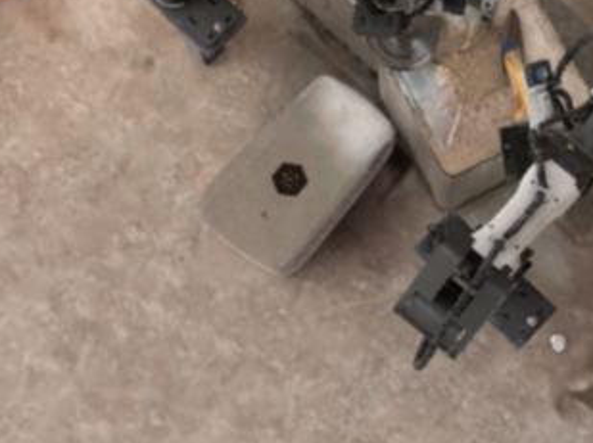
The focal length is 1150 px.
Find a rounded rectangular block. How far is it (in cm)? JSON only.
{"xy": [304, 148], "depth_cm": 182.5}
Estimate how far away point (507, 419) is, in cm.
189.7
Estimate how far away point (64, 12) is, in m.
1.958
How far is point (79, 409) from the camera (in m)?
1.921
